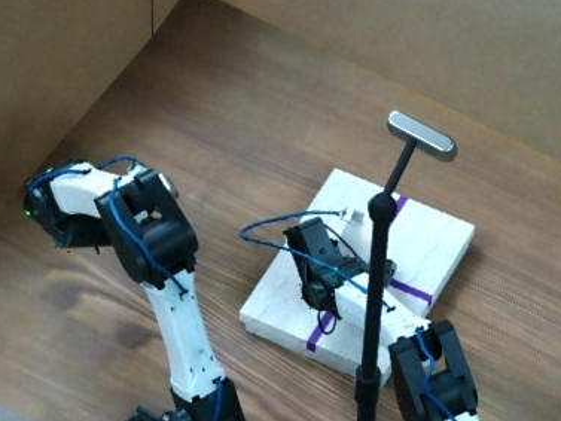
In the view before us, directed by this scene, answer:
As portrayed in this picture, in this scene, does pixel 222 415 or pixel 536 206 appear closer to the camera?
pixel 222 415

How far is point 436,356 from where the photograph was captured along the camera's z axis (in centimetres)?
406.2

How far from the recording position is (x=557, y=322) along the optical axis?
444.7cm

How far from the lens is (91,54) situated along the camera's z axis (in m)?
4.596

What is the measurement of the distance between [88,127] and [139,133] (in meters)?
0.078

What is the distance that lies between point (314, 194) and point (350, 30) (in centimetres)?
28.3

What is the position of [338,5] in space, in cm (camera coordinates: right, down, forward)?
(8.9, -31.5, 467.2)

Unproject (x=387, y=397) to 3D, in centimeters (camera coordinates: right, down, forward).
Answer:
(15.3, 26.8, 435.6)

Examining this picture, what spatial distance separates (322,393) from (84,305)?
37.8 cm

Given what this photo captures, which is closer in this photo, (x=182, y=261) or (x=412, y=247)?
(x=182, y=261)

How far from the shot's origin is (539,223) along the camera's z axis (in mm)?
4560

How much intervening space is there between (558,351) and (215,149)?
62.5cm

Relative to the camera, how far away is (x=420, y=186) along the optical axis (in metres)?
4.600

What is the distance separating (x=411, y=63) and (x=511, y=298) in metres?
0.430

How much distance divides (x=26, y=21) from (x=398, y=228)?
0.631m

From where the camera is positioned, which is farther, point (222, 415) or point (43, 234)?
point (43, 234)

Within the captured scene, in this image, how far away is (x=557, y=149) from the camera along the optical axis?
4.622 meters

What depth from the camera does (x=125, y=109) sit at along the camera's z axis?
4.682 meters

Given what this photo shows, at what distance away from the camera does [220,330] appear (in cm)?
442.3

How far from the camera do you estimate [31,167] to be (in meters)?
4.586

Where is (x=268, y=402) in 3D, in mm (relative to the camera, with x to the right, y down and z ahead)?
(-17, 274, 4347)
